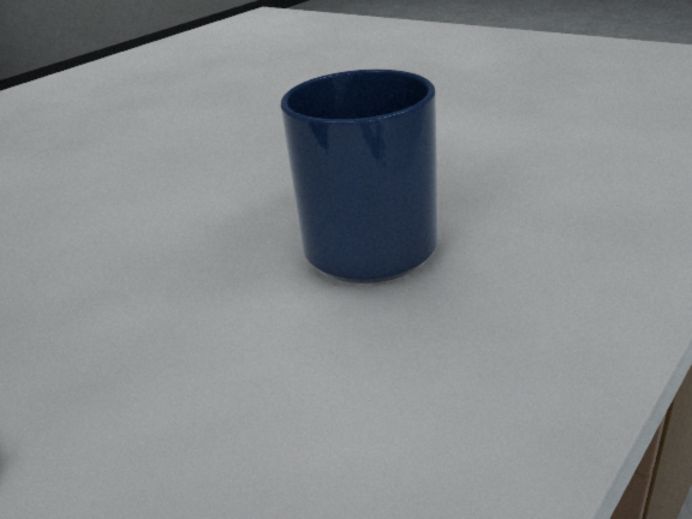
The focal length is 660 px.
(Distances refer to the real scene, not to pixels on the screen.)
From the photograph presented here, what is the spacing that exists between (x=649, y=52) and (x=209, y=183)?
0.460 m

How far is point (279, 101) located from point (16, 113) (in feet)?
0.907

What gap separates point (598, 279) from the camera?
34.5 cm

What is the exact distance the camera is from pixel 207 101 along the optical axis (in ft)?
2.142

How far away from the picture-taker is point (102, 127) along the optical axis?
616mm

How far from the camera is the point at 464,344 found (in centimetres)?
31.2

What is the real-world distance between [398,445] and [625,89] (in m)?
0.442

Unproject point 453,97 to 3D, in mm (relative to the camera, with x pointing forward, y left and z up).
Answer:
(596, -97, 146)

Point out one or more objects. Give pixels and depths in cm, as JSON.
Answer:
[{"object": "blue mug", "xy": [359, 159], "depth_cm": 31.7}]

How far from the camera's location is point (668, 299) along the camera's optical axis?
325 millimetres

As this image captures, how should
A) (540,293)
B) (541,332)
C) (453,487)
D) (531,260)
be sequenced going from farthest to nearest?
(531,260) → (540,293) → (541,332) → (453,487)

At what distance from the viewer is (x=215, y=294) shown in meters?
0.366

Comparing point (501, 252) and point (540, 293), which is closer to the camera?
point (540, 293)

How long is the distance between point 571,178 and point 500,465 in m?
0.252

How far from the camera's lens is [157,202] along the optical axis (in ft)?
1.548

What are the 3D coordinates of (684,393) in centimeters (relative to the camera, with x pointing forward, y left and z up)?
(62.9, -32.4, -12.8)

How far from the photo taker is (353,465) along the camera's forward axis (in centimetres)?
25.8

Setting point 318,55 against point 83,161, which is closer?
point 83,161
